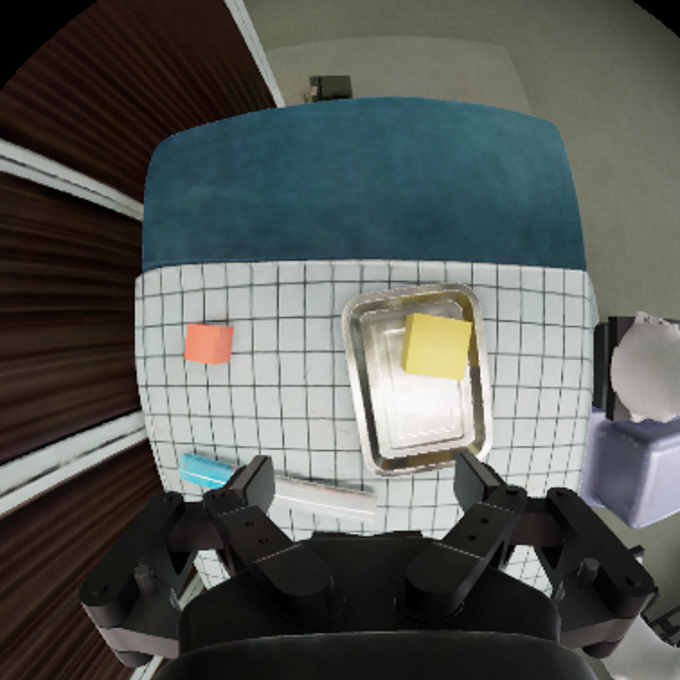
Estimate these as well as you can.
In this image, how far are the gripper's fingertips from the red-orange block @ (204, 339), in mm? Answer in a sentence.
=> The red-orange block @ (204, 339) lies roughly 330 mm from the fingertips.
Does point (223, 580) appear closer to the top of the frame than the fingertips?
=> No.
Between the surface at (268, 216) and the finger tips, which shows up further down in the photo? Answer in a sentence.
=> The finger tips are further down in the photo.
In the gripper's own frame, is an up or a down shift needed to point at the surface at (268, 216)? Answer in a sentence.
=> To aim directly at the surface at (268, 216), the end effector must shift, in its own frame, up.
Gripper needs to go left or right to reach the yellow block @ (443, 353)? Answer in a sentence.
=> To line up with the yellow block @ (443, 353), the gripper must shift right.
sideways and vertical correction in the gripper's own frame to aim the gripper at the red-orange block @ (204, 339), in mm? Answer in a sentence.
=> The sideways and vertical offset from the gripper's axis to the red-orange block @ (204, 339) is 205 mm left and 60 mm up.
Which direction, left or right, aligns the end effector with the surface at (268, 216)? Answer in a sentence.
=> Compared with the jaws, the surface at (268, 216) is off to the left.
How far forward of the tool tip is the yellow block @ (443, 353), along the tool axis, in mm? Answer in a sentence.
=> Measured along the approach axis, the fingertips are short of the yellow block @ (443, 353) by 217 mm.
